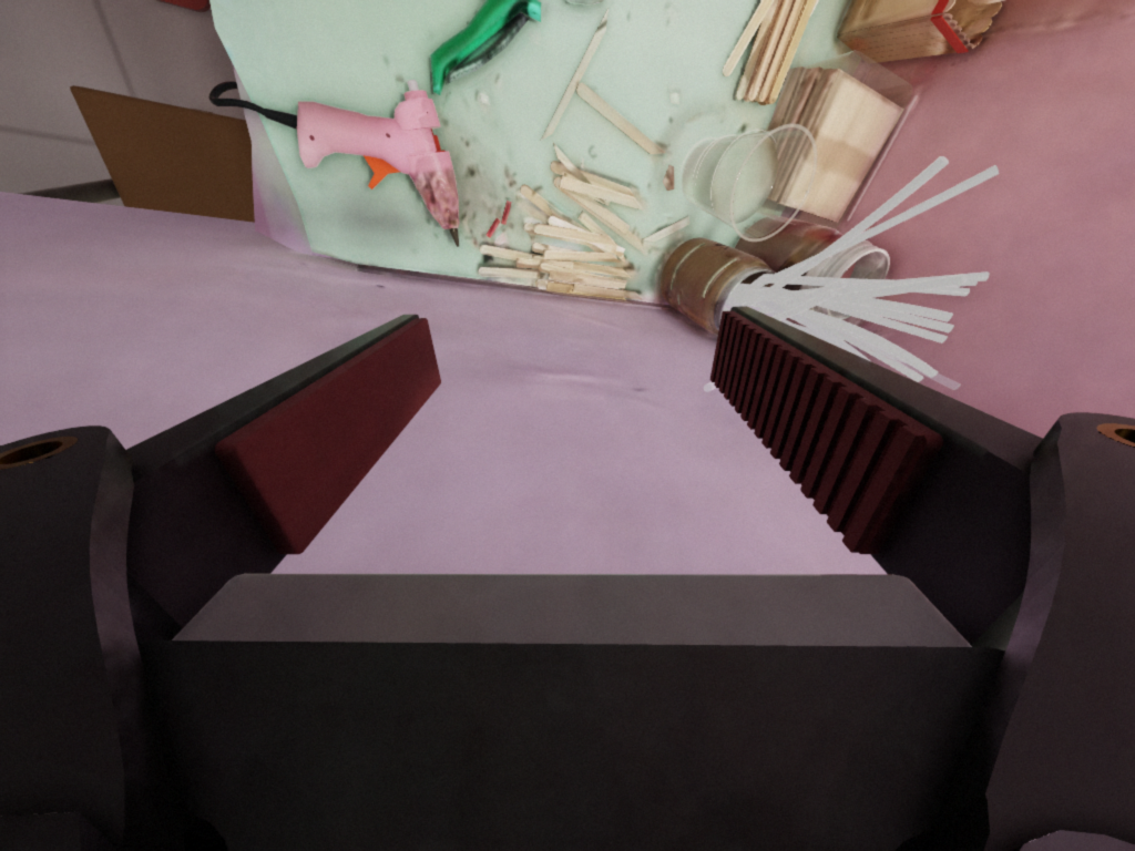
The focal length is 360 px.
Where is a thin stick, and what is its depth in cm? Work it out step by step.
Location: (632, 134)
Edge pixels: (577, 86), (658, 153)
Apparent span = √((658 - 577)² + (153 - 86)²) = 105 px
Real span ≈ 10.8 cm
Depth = focal length · real span / apparent span = 360 · 10.8 / 105 = 37.0 cm
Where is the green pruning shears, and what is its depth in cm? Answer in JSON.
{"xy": [491, 31], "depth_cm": 28.9}
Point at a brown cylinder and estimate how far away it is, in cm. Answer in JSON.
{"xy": [704, 287], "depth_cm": 41.0}
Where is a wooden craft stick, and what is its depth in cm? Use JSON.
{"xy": [807, 3], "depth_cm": 34.0}
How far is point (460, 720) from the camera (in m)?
0.02
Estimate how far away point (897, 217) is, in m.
0.29
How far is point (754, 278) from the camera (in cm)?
44.3
